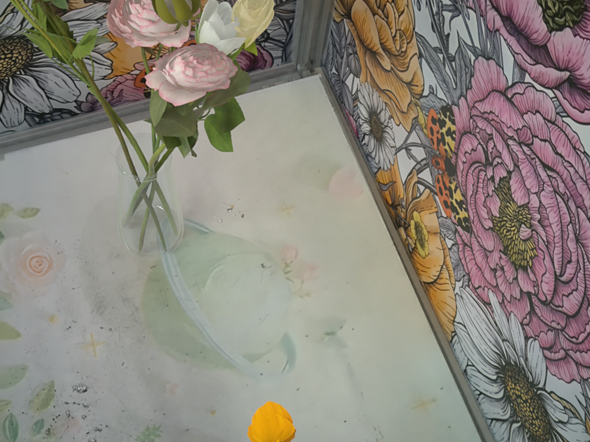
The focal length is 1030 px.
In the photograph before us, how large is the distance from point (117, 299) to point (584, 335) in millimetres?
616

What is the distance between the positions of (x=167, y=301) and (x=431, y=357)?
13.93 inches

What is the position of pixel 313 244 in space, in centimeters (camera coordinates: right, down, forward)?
(2.5, 3.2, 141.5)

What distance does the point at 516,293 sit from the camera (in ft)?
3.766

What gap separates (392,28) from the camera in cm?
129.0

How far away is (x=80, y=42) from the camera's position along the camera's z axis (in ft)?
3.650

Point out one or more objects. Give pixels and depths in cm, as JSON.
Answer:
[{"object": "white flower", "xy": [218, 26], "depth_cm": 98.8}, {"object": "pale pink flower spray", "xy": [186, 75], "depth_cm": 90.7}, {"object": "orange poppy spray", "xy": [266, 419], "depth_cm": 99.6}]

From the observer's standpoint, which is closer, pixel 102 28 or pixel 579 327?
pixel 579 327

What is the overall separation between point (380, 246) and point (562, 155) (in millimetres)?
477

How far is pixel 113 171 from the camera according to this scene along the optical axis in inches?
56.86

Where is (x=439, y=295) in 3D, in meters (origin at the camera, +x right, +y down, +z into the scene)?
(0.194, 0.100, 1.376)

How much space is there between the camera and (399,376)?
1.334 meters

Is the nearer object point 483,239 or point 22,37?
point 483,239

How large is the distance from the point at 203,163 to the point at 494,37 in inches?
21.49

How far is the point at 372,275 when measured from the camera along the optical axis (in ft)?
4.592

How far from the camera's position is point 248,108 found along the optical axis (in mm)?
1512

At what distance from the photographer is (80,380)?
1298 mm

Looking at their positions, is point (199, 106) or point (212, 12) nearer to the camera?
point (212, 12)
